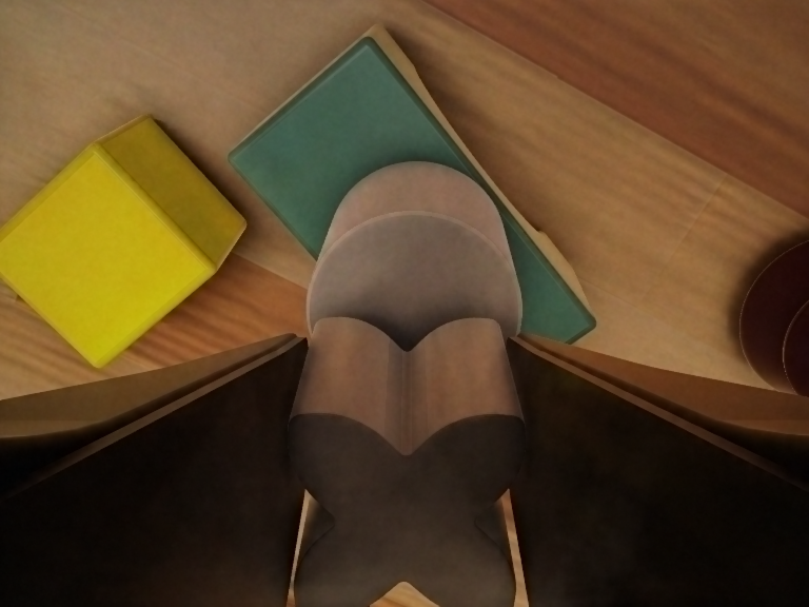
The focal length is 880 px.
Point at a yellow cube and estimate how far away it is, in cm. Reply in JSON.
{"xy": [146, 236], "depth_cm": 14.5}
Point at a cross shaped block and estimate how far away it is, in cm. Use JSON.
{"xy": [379, 435], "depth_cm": 8.7}
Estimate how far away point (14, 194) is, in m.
0.17
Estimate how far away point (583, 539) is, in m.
0.07
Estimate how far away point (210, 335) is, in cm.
18.3
